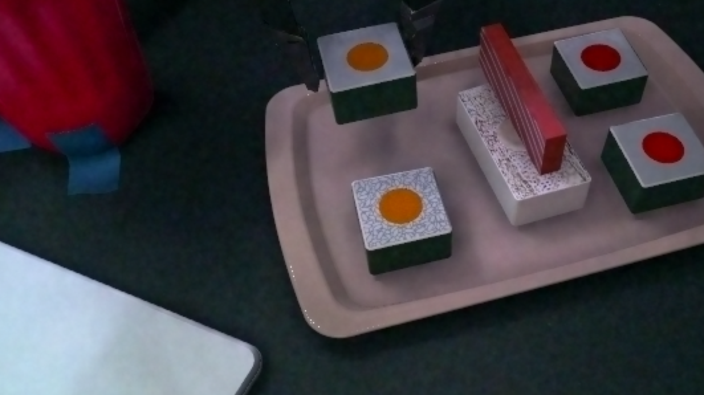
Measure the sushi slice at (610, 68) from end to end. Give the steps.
True size ≈ 4.4 cm
Edge pixels: (555, 81), (642, 62)
Size in the image = sqrt((642 - 555)^2 + (81 - 62)^2) = 89 px
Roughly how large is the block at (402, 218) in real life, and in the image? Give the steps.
True size ≈ 4.1 cm
Edge pixels: (392, 173), (414, 266)
Size in the image = sqrt((414 - 392)^2 + (266 - 173)^2) = 96 px
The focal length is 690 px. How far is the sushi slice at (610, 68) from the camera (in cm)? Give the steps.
Depth = focal length * true size / size in the image = 690 * 4.4 / 89 = 34.1 cm
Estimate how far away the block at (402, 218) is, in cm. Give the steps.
Depth = focal length * true size / size in the image = 690 * 4.1 / 96 = 29.5 cm
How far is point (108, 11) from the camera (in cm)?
29.6
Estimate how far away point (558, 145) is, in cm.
29.0
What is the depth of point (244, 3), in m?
0.421
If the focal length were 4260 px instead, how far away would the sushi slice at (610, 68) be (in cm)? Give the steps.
Depth = focal length * true size / size in the image = 4260 * 4.4 / 89 = 210.6 cm
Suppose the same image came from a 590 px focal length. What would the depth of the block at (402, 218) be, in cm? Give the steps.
Depth = focal length * true size / size in the image = 590 * 4.1 / 96 = 25.2 cm
